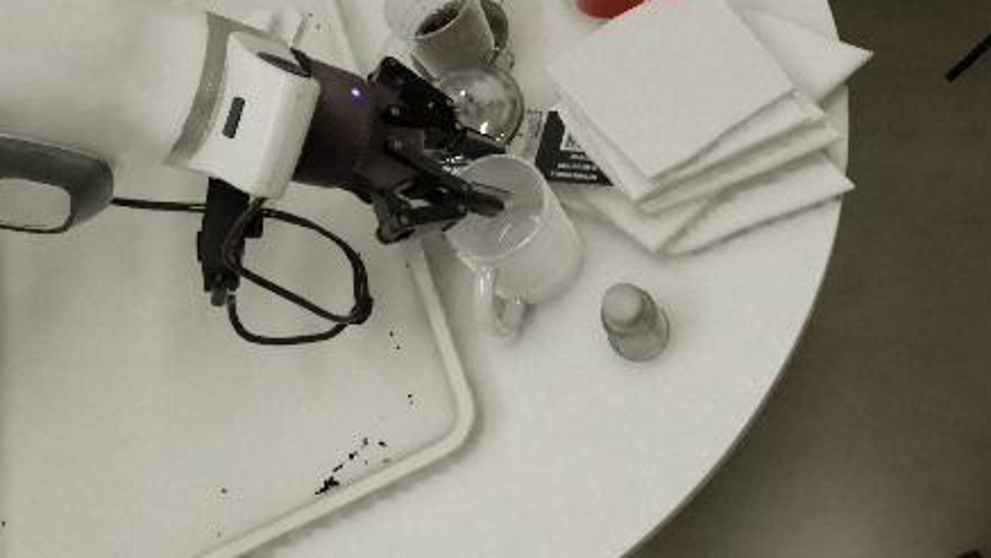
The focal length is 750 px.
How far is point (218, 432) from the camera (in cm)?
61.4
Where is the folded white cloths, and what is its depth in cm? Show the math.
Pixel: (713, 62)
Edge pixels: (594, 127), (748, 25)
Span in the image = sqrt((748 - 594)**2 + (127 - 25)**2) = 185 px
True span ~ 13.4 cm
Distance from the camera = focal length * true span / span in the image = 750 * 13.4 / 185 = 54.3 cm
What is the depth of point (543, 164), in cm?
59.0
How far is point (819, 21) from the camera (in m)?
0.617
